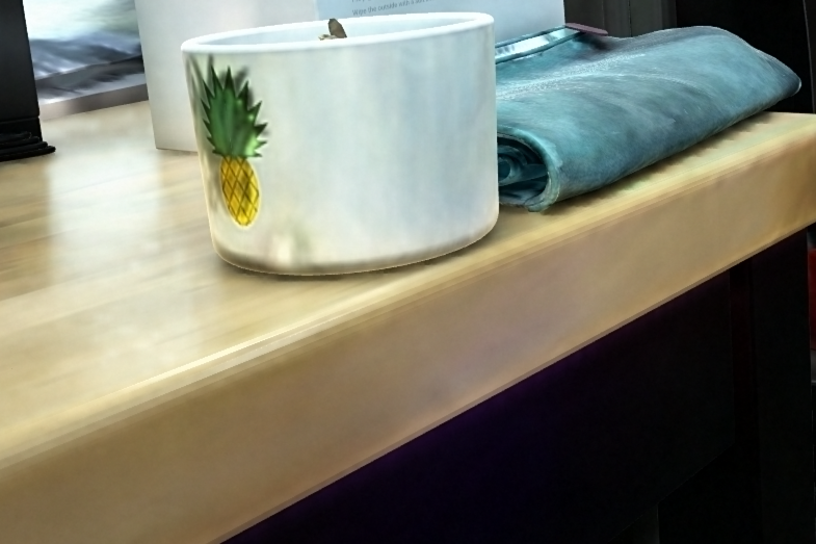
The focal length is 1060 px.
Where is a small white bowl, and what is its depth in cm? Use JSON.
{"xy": [306, 172], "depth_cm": 24.4}
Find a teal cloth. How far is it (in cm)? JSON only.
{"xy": [569, 105], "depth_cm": 33.1}
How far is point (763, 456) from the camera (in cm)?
40.4
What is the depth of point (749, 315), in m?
0.391
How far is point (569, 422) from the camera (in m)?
0.320
